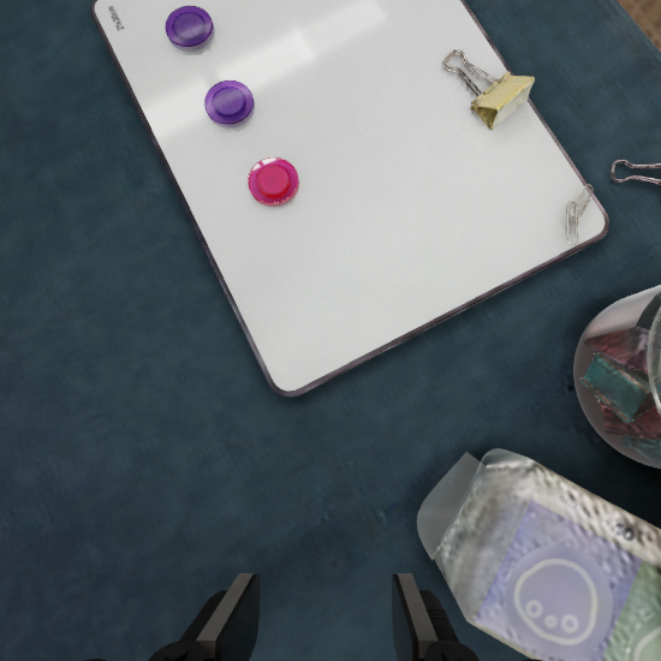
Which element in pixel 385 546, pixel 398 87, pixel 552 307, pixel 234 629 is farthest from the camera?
pixel 398 87

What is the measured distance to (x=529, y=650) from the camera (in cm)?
13.3

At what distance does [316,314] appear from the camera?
0.663ft

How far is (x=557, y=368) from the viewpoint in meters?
0.195

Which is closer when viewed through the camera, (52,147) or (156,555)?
(156,555)

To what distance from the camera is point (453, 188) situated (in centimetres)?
21.3

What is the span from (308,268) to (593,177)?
0.189 metres

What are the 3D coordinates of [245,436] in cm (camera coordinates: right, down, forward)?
(-4.7, 6.1, 19.7)

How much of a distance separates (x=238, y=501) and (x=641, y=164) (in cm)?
31.9

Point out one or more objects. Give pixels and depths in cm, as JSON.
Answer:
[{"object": "whiteboard", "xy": [433, 194], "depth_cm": 21.3}, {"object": "pink round magnet", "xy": [271, 186], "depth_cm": 21.1}, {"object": "yellow binder clip", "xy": [496, 97], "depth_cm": 21.2}]

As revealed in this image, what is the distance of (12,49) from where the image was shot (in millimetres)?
253

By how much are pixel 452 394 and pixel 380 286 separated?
0.075 metres

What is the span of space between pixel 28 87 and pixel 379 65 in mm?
230

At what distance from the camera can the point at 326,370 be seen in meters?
0.195

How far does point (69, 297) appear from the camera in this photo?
0.218 metres

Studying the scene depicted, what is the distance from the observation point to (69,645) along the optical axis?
7.11 inches

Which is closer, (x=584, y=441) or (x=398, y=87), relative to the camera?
(x=584, y=441)

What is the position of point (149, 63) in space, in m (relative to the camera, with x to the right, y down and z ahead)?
(-0.116, -0.171, 0.239)
